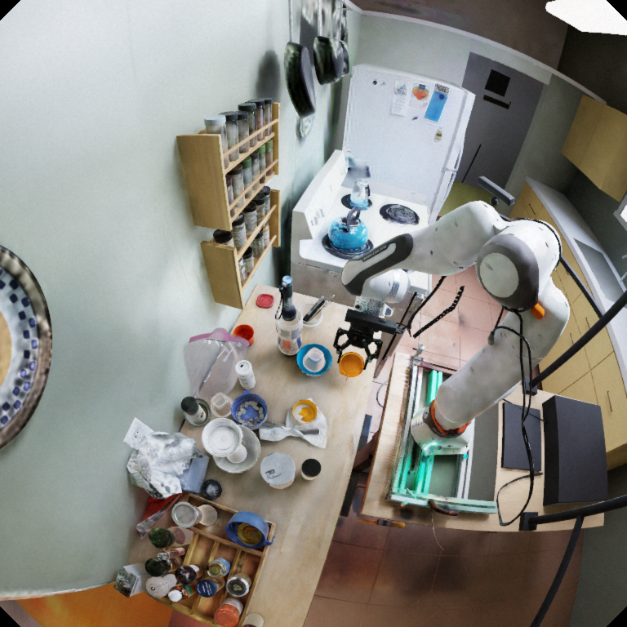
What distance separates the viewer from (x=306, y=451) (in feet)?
2.621

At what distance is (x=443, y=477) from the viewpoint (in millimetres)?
790

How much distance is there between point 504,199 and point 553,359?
1.707 meters

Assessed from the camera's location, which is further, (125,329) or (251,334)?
(251,334)

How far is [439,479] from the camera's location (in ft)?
2.576

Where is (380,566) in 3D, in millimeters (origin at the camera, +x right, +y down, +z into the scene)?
(370, 1404, 1191)

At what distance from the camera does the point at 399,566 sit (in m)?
1.186

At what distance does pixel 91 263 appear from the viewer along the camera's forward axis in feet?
1.236

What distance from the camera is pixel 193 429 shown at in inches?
31.91

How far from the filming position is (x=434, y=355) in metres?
2.080

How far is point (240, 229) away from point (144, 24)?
56.2 cm

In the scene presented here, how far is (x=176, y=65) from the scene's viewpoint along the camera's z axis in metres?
0.376

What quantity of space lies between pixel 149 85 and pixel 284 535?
105.7 cm

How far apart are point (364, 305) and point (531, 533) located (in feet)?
6.741

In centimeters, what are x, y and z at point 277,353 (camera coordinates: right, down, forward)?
(-12.4, 13.5, 100.0)

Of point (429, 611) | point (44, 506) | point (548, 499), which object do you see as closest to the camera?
point (44, 506)

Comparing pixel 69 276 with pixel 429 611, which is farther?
pixel 429 611
